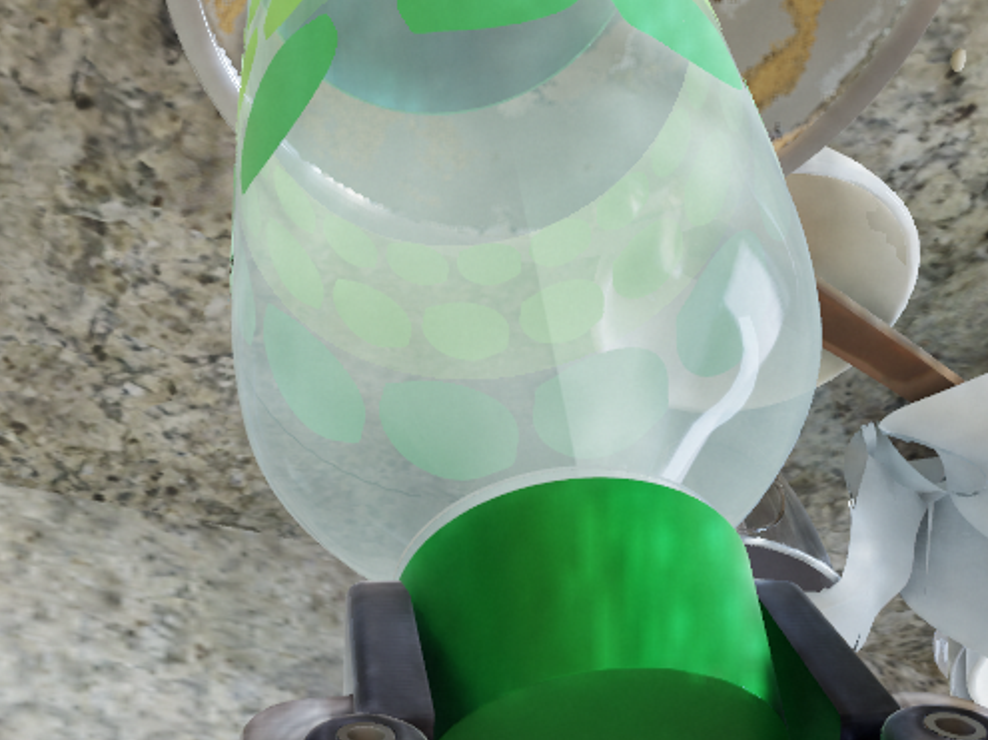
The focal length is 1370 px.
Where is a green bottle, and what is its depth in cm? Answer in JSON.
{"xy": [470, 202], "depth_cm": 15.9}
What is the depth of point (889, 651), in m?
0.859
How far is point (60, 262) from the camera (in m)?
0.586
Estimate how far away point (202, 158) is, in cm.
54.9
